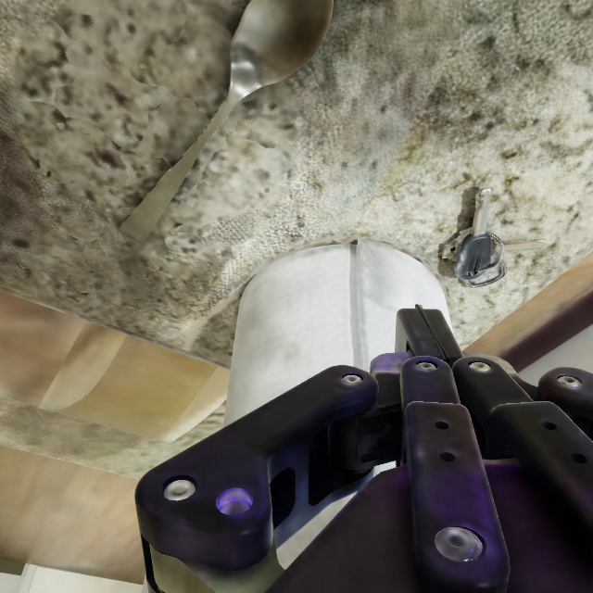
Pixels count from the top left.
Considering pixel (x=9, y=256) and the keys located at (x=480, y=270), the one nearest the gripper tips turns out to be the keys located at (x=480, y=270).
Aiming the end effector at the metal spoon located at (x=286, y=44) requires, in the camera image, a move up.
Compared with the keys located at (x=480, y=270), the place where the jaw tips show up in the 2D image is lower.
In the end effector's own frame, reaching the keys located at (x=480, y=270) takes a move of 6.3 centimeters to the right, 2.2 centimeters down and 13.6 centimeters forward.
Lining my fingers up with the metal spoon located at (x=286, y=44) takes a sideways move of 4.5 centimeters to the left.
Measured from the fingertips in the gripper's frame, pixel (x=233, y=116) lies 7.2 centimeters to the left, 6.3 centimeters up and 10.6 centimeters forward.
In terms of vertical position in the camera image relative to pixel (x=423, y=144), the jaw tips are further down.
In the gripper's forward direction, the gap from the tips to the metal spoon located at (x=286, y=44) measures 8.6 centimeters.
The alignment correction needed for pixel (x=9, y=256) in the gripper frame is 21.6 centimeters to the left and 1.8 centimeters down.
